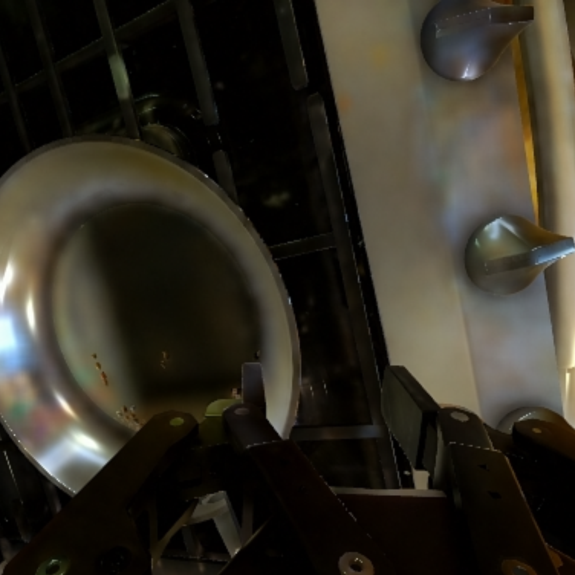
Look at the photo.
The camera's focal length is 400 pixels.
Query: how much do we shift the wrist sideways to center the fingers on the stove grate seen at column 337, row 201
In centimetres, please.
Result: 2.4 cm right
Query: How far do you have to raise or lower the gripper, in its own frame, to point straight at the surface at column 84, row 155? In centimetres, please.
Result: 10.3 cm up
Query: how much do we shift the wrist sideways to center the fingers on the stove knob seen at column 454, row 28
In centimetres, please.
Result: 7.8 cm right
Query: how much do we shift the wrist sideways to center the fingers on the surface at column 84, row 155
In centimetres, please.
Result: 13.7 cm left
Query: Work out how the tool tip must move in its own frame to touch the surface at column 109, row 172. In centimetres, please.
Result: 12.7 cm left, then 9.4 cm up, then 13.3 cm forward
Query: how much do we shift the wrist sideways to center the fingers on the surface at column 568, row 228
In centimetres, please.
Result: 19.5 cm right
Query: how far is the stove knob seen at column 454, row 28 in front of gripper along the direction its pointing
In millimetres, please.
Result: 86 mm
